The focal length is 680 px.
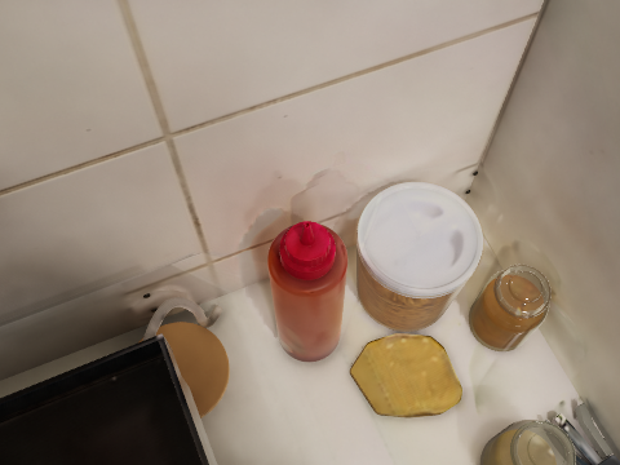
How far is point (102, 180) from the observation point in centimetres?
58.2

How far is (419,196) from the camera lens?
2.572 feet

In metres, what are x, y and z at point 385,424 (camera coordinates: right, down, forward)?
(0.092, 0.233, 0.822)

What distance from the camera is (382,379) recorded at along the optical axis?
0.84 m

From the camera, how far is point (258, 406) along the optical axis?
2.732ft

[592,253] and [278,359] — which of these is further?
[278,359]

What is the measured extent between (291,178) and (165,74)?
230 millimetres

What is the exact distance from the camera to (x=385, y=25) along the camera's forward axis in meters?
0.56

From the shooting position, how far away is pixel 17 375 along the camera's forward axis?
33.52 inches

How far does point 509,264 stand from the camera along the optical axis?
2.908ft

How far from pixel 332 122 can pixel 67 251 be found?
284mm

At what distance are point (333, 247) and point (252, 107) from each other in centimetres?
15.7

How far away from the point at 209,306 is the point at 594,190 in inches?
19.38

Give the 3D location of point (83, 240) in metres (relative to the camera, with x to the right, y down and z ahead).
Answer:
(-0.217, 0.008, 0.651)

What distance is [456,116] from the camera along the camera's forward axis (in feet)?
2.41

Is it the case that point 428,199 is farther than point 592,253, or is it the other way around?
point 428,199

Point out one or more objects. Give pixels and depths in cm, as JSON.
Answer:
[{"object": "orange sauce squeeze bottle", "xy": [300, 331], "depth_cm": 74.9}, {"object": "flat yellow slab", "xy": [392, 371], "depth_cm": 84.4}]

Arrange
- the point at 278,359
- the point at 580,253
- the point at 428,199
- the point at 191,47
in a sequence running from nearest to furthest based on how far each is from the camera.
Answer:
the point at 191,47, the point at 580,253, the point at 428,199, the point at 278,359
